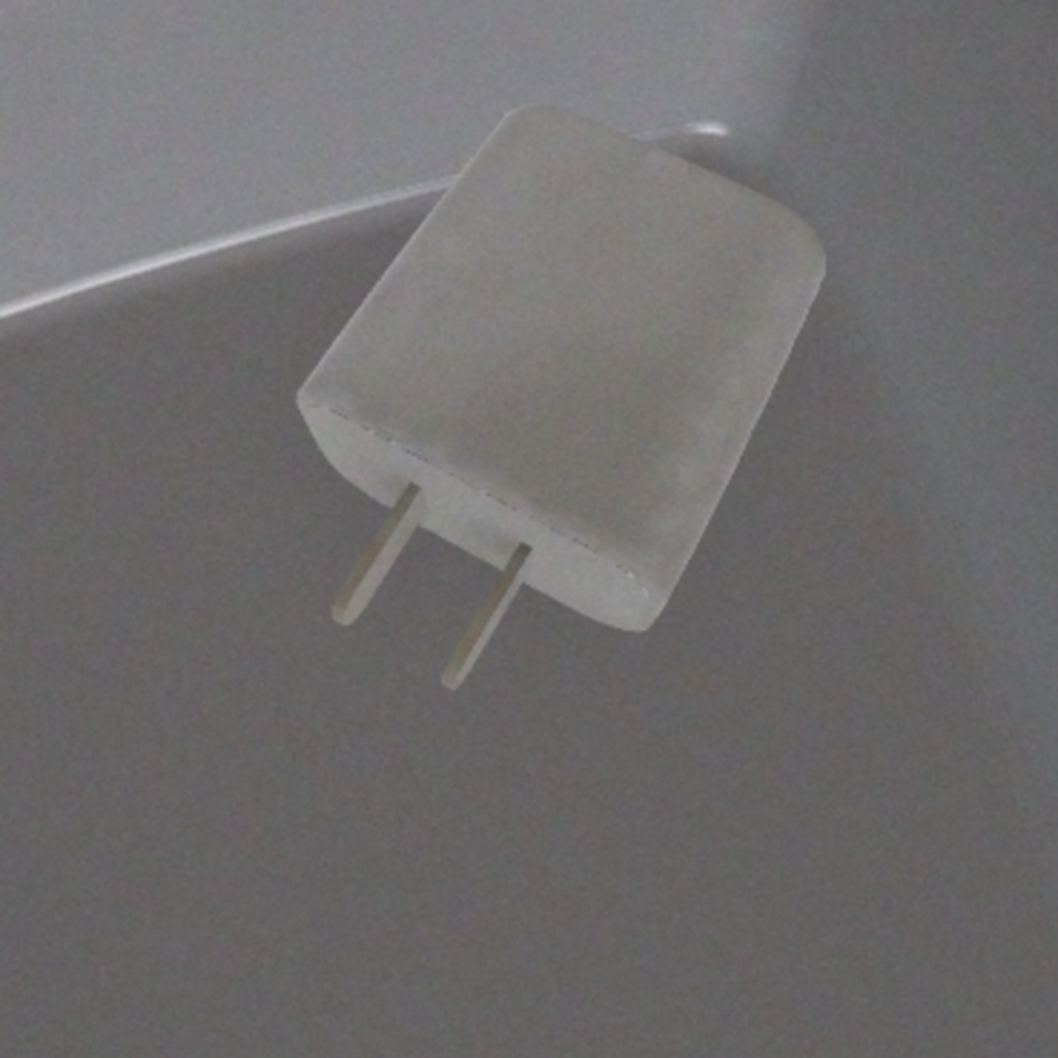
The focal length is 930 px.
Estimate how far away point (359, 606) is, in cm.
9.2
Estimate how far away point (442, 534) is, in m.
0.105
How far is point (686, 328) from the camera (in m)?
0.087
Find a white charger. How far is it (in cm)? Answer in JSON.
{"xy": [615, 285], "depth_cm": 9.0}
